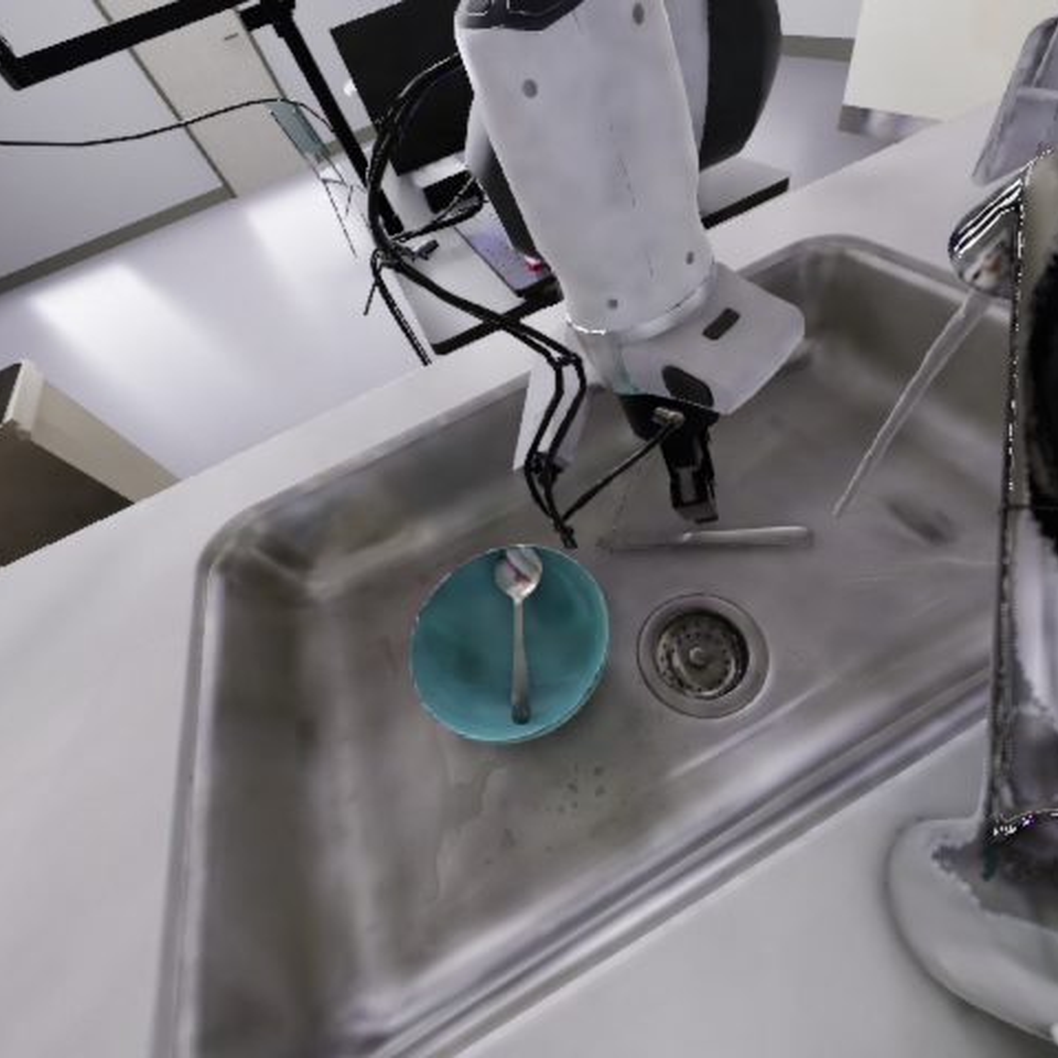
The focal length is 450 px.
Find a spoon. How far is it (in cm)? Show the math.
Position in the image: (519, 583)
Edges: (519, 546), (519, 725)
Span in pixels = 725 - 546 = 179 px
Physical span ≈ 15.6 cm
Distance from the camera = focal length * physical span / span in pixels = 450 * 15.6 / 179 = 39.2 cm
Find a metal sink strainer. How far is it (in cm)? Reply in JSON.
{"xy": [702, 668], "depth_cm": 43.5}
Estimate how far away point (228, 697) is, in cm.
35.3
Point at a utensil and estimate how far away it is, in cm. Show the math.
Position in the image: (785, 534)
Edges: (595, 541), (813, 535)
Span in pixels = sqrt((813 - 595)^2 + (541 - 535)^2) = 218 px
Physical span ≈ 21.9 cm
Distance from the camera = focal length * physical span / span in pixels = 450 * 21.9 / 218 = 45.2 cm
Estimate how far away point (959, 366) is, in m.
0.44
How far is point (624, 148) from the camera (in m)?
0.18
